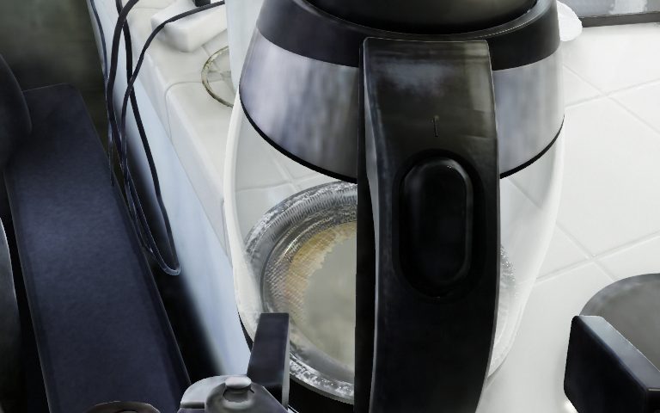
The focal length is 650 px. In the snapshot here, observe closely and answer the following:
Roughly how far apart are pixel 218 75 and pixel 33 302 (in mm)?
418

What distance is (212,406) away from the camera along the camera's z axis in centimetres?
11.0

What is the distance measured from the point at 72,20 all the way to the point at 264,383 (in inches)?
49.43

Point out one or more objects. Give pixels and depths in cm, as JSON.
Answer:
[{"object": "paper towel stand", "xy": [203, 75], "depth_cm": 58.0}, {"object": "white power strip", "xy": [203, 26], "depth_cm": 61.6}]

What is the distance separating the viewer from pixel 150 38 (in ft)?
1.991

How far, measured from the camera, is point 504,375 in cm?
36.4

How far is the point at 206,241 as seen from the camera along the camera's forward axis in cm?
65.3

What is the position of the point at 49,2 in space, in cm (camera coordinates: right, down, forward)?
(-51.3, -37.3, 118.1)

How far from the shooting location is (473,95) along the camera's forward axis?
0.634 ft

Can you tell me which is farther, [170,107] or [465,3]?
[170,107]

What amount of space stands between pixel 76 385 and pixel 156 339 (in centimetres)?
10.0

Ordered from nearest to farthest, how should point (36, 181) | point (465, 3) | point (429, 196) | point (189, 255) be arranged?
point (429, 196) < point (465, 3) < point (189, 255) < point (36, 181)

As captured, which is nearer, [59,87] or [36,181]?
[36,181]

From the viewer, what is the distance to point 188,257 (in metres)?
0.829

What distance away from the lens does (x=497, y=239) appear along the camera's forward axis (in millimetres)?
177

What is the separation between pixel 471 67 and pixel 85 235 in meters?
0.782

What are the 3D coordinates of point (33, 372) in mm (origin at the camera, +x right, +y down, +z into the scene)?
(-428, 240, 932)

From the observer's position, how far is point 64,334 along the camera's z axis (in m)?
0.764
